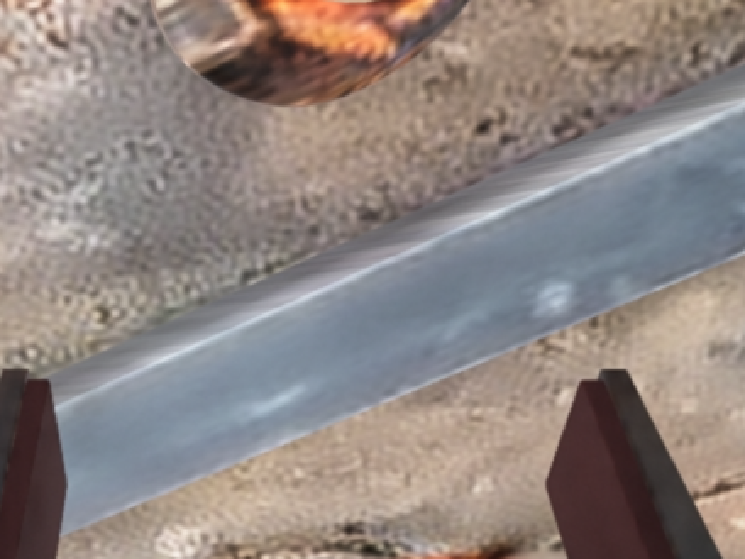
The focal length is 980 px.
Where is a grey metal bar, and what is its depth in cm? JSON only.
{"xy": [408, 331], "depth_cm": 23.7}
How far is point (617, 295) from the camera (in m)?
0.23
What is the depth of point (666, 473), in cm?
12.1
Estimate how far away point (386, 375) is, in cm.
24.1
